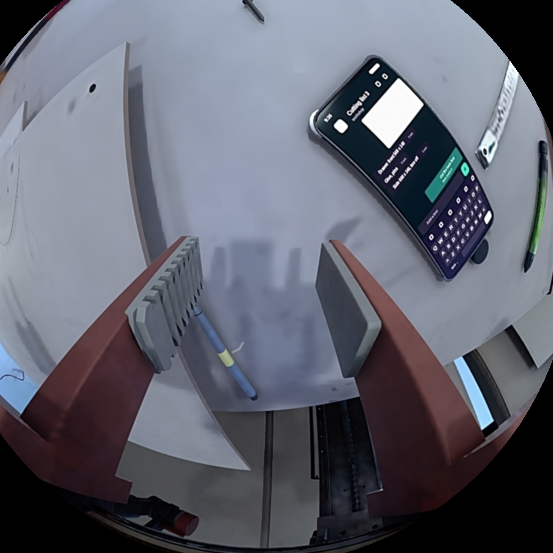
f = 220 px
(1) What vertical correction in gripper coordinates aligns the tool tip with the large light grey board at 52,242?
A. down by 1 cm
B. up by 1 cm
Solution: A.
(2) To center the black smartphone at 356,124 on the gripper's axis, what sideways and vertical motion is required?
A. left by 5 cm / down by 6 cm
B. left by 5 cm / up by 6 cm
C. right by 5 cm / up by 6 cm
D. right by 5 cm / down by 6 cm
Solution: C.
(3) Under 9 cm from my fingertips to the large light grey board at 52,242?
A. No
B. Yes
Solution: A.
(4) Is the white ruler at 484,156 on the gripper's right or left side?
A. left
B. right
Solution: B.
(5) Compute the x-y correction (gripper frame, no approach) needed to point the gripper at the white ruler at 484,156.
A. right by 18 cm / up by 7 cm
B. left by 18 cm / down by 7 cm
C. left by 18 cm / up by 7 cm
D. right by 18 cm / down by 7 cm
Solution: A.
